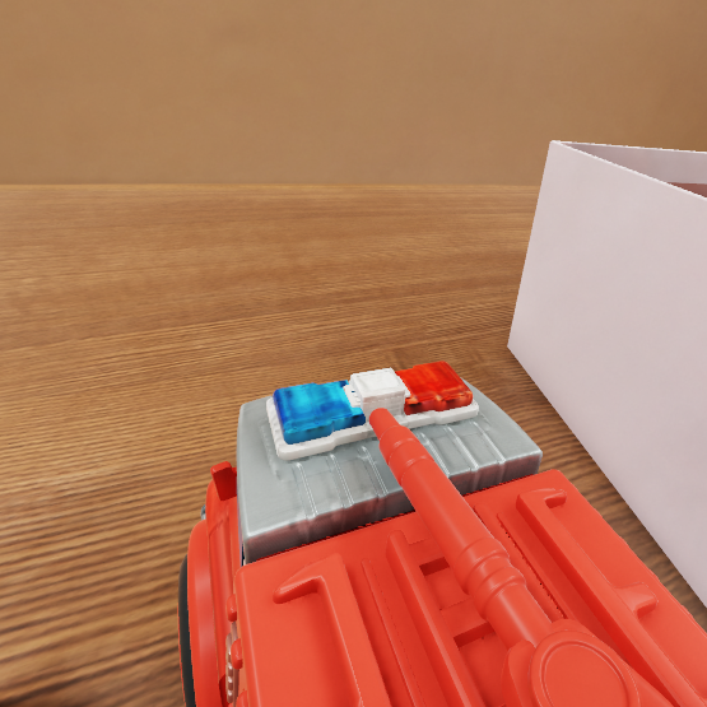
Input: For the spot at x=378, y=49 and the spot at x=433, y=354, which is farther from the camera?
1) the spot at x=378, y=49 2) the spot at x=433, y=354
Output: 1
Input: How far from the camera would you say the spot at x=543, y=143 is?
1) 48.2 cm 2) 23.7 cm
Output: 1
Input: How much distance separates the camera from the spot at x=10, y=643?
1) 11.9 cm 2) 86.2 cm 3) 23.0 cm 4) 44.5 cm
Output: 1
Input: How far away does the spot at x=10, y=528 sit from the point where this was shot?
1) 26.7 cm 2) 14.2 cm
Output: 2
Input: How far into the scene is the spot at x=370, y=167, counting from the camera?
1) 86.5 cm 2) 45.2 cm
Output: 2
